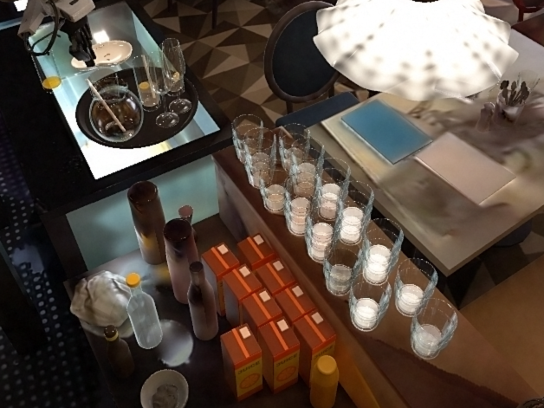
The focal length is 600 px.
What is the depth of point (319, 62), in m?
2.768
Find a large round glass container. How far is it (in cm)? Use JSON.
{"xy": [120, 117], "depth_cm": 158.1}
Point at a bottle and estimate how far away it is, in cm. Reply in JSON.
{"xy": [151, 328], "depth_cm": 145.8}
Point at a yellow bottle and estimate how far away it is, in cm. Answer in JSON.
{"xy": [327, 376], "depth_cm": 129.0}
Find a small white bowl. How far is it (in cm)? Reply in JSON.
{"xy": [145, 395], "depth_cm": 140.7}
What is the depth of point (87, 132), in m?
1.663
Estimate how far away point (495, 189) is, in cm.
208.1
